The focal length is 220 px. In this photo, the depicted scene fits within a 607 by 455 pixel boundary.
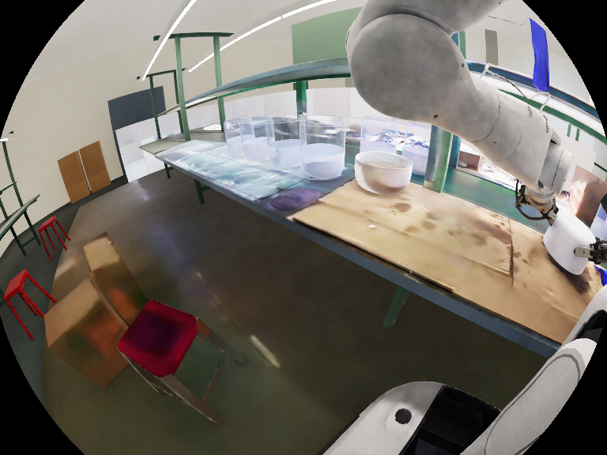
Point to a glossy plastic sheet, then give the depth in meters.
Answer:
[216,166], 0.940 meters

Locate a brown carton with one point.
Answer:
(95, 351)

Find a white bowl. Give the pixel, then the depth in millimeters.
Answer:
(549, 238), 279 millimeters

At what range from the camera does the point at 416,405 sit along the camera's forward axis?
1.283ft

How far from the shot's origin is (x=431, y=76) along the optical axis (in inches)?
4.73

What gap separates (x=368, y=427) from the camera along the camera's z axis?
37.0 centimetres

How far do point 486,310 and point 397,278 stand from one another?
0.588 ft

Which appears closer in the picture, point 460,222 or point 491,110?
point 491,110

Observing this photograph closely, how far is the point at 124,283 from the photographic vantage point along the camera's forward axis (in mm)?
804

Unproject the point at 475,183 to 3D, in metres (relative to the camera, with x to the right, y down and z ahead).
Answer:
(0.708, -0.181, 0.689)

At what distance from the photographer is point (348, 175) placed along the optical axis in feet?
2.343

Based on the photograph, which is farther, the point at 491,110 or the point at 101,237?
the point at 101,237

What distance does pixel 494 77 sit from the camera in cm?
32.1

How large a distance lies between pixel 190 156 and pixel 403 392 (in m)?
1.591

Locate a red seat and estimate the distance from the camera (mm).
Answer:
(151, 331), 543 mm

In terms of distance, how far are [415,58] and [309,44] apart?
830 millimetres

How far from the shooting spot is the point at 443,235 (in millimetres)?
403

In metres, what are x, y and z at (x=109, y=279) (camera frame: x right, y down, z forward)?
(-0.926, 0.247, 0.726)

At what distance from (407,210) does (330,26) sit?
0.733 m

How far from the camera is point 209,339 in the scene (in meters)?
0.661

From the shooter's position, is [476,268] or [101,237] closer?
[476,268]
